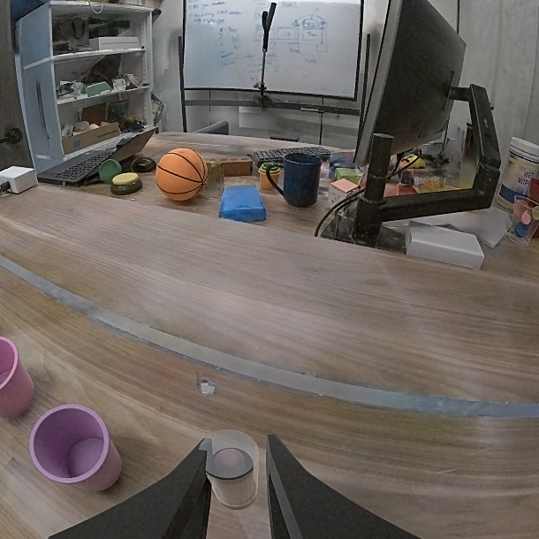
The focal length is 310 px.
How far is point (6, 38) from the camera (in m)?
0.982
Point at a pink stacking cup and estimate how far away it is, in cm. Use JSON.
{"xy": [4, 384], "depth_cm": 17.9}
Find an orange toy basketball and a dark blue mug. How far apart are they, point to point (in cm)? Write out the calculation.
Orange toy basketball: at (185, 173), depth ≈ 62.8 cm
Dark blue mug: at (303, 174), depth ≈ 61.9 cm
Difference across the image ≈ 24.2 cm
Depth difference = 62.8 - 61.9 = 0.9 cm
Straight-line distance = sqrt(difference across the image^2 + depth difference^2) = sqrt(24.2^2 + 0.9^2) = 24.2 cm
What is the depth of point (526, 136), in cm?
72.2
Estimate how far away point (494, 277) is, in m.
0.374
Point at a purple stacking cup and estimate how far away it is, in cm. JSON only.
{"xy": [55, 436], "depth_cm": 16.8}
